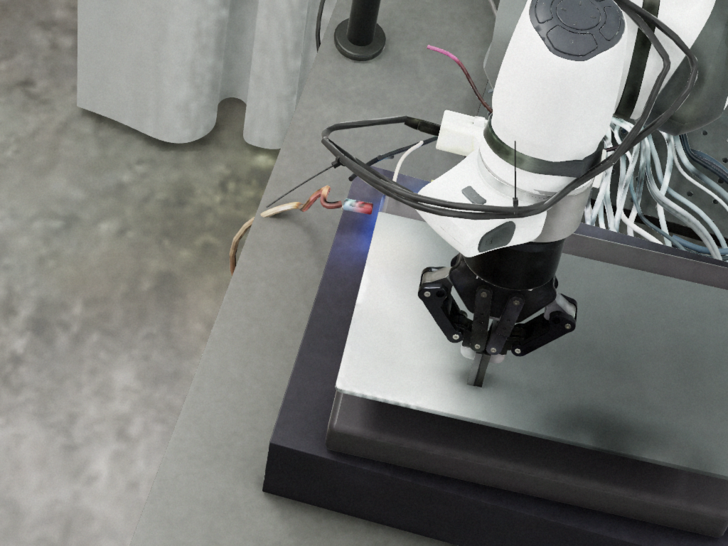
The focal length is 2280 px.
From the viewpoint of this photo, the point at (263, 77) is 3.16 metres away.
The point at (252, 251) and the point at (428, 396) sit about 0.36 metres from each other.
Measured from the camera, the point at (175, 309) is 3.18 metres away.
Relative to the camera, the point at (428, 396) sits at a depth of 1.80 metres.
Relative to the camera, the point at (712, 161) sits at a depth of 2.18 metres.
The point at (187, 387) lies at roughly 3.12 metres from the camera.
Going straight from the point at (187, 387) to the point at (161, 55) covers 0.46 metres.
